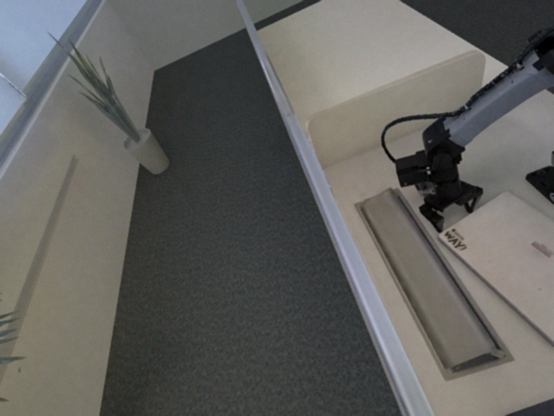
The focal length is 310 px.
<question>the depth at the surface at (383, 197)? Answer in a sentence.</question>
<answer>That's 35.6 inches.</answer>
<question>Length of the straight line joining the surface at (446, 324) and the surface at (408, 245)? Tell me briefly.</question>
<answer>7.9 inches or so.</answer>
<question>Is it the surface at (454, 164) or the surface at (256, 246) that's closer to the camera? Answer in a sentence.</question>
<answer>The surface at (454, 164) sits closer.</answer>
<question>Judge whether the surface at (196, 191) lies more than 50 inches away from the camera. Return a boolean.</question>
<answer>true</answer>
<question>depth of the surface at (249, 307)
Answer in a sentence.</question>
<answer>It's roughly 67.3 inches from the lens.</answer>
